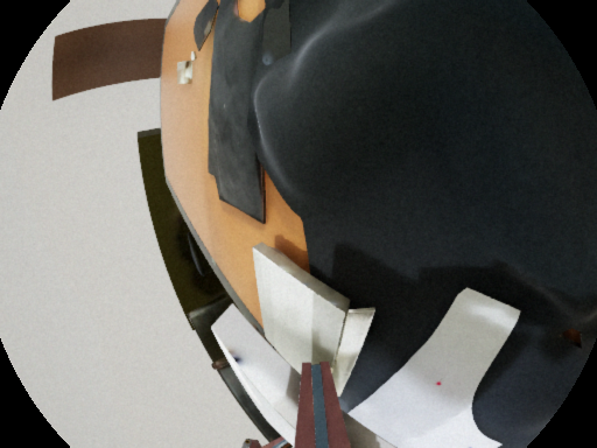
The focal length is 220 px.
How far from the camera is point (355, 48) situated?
84mm

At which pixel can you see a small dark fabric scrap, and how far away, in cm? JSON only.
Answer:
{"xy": [202, 29], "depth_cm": 31.0}

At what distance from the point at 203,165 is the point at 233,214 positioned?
6.81 inches

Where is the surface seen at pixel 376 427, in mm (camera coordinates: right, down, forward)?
(116, 305, 215)

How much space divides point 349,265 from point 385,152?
9.9 cm

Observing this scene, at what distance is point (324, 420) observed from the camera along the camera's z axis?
0.198 feet

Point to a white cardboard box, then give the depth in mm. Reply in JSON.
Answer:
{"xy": [250, 355], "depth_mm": 111}

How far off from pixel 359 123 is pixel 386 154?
0.099 ft

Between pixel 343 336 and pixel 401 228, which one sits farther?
pixel 343 336

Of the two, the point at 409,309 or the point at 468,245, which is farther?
the point at 409,309

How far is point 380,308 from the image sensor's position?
16.8 centimetres

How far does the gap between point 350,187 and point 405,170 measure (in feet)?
0.151

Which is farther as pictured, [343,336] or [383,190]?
[343,336]

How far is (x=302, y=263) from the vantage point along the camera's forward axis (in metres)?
0.255

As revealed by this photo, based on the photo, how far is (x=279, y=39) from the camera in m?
0.171

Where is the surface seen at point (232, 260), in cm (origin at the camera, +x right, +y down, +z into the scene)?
(-14.4, 8.0, 46.3)

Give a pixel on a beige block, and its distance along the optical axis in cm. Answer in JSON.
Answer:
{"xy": [185, 78], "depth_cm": 40.1}

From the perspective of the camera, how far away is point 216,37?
270 mm

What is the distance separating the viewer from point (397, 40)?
0.068m

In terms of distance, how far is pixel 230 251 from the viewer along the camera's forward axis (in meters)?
0.457
